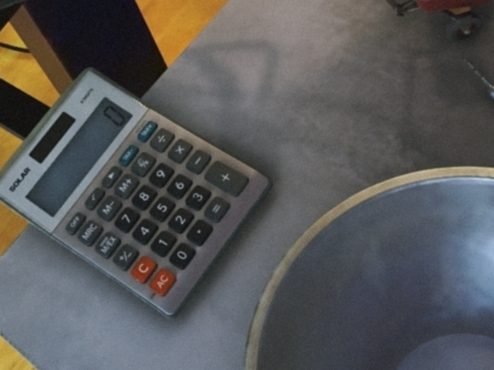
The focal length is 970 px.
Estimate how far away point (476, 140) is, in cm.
55.1
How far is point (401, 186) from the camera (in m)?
0.470
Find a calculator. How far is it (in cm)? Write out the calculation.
Location: (80, 162)
Endpoints: (81, 257), (176, 121)
Apparent size = sqrt((176 - 81)^2 + (257 - 121)^2) = 166 px
Actual size ≈ 10.2 cm
Distance = focal length * actual size / apparent size = 970 * 10.2 / 166 = 59.6 cm
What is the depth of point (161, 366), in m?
0.546
